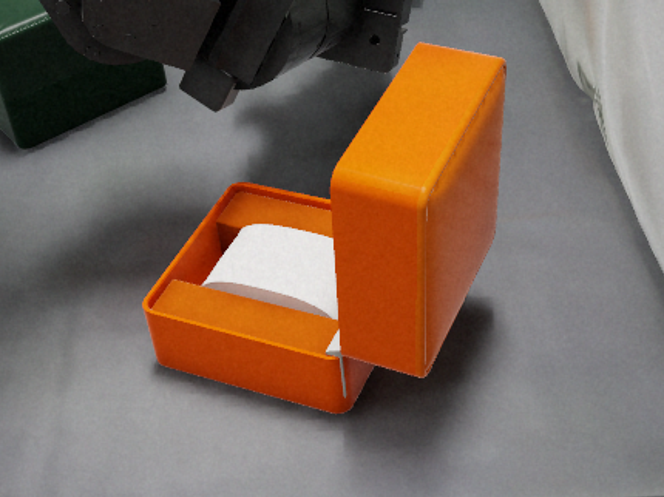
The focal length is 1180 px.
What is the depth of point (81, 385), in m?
0.56
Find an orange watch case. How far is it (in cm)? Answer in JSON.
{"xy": [419, 267], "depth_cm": 44.2}
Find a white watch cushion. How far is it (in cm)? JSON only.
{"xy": [289, 267], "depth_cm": 54.1}
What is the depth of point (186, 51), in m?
0.52
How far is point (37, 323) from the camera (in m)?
0.59
